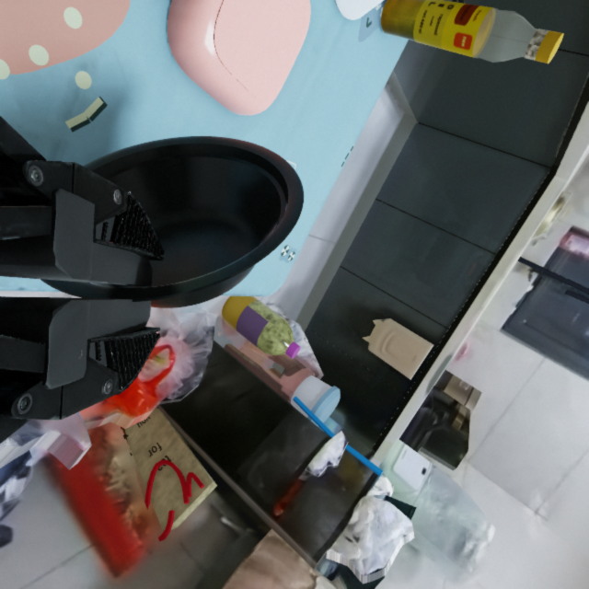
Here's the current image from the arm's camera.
How far is the spot at pixel (183,171) from me, looking through this camera? [inches] A rough figure will do. Leave out the unit.
Answer:
11
How far is the spot at pixel (51,372) from me, looking through this camera? [inches] A rough figure will do. Leave out the unit.
Answer:
4
How far is the yellow oil bottle near (452,34) from me, looking through this camera? [inches] A rough figure will do. Leave out the unit.
Answer:
17
